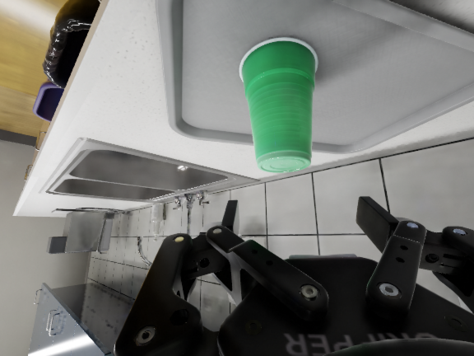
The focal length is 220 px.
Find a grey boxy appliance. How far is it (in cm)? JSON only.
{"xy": [78, 224], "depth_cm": 157.7}
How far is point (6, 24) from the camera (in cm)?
108.5
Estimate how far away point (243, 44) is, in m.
0.225
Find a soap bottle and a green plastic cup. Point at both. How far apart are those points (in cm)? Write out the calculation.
Soap bottle: at (155, 219), depth: about 129.1 cm
Green plastic cup: at (290, 76), depth: about 21.5 cm
Offset across the image: about 70.8 cm
Depth offset = 129.1 - 21.5 = 107.6 cm
Straight-line distance = sqrt(offset across the image^2 + depth offset^2) = sqrt(70.8^2 + 107.6^2) = 128.8 cm
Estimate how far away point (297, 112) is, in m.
0.212
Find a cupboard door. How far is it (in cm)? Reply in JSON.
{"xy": [59, 346], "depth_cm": 111.6}
